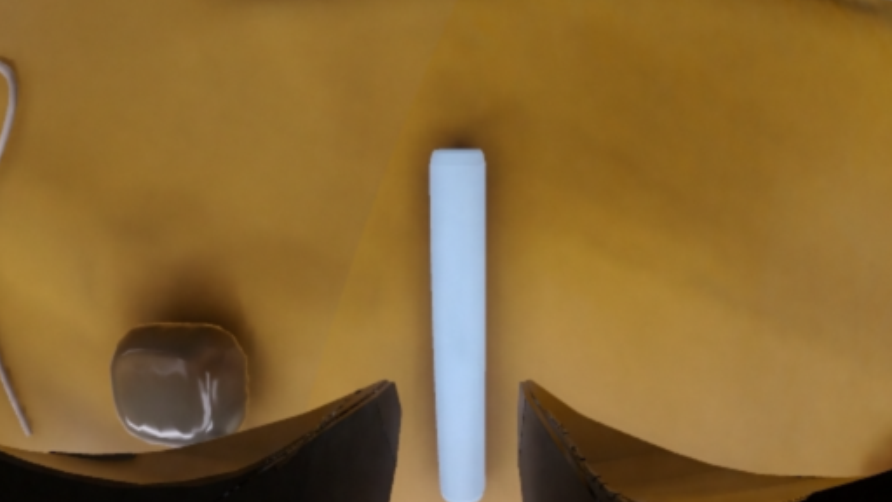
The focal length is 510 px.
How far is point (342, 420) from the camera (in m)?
0.069
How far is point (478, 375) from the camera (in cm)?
13.2
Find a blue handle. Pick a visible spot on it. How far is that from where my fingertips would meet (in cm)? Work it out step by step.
Where the fingertips would meet: at (454, 374), depth: about 10.6 cm
Blue handle: at (462, 265), depth: about 12.2 cm
Forward = object depth - fingertip depth = 12.2 - 10.6 = 1.6 cm
Right of the fingertips: about 0.1 cm
Down from the fingertips: about -2.3 cm
Total distance = sqrt(forward^2 + right^2 + down^2) = sqrt(1.6^2 + 0.1^2 + (-2.3)^2) = 2.8 cm
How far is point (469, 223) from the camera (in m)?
0.120
